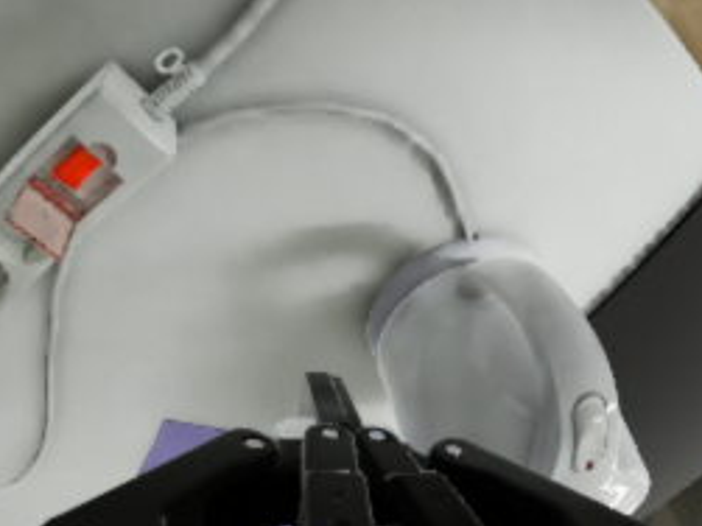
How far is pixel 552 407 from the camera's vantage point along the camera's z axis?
21.1 cm

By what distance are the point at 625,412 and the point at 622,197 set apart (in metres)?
0.289

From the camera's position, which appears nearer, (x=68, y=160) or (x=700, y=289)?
(x=68, y=160)

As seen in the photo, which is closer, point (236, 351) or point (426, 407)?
point (426, 407)

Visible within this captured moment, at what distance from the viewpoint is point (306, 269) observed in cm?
34.4

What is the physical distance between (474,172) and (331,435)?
23.8cm

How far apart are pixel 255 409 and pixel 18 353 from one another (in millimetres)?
187

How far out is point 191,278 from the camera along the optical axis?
1.070ft

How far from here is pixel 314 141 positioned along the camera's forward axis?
292 mm

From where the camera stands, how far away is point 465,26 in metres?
0.270

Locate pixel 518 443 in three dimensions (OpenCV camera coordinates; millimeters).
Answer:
(82, 82, 247)

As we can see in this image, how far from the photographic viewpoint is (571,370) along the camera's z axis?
0.211m

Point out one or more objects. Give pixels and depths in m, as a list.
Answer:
- power cable (244,26): 0.228 m
- kettle cord (314,104): 0.265 m
- white power strip (113,155): 0.227 m

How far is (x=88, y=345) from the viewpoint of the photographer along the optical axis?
33.7cm

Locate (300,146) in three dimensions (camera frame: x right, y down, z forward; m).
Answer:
(-0.025, -0.062, 0.292)

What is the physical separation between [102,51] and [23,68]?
0.130 ft

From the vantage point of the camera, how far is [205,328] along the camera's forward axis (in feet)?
1.159
